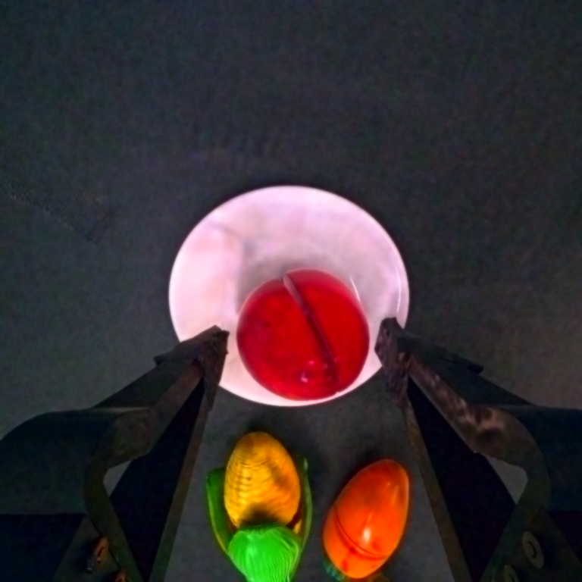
**After a 1.5 inches push forward along its pointing axis, is the end effector still shy of point (x=96, y=211)?**
no

**How much space is there between your fingertips and point (x=51, y=55)?**
5.2 inches

**Am I, at my fingertips, closer than 7 inches to point (x=495, y=380)?**
yes

**Left of the end effector or right of it, where's point (x=96, y=211)?**
left

**in gripper-cam coordinates, is point (x=96, y=211) an up move or a down move?**
up

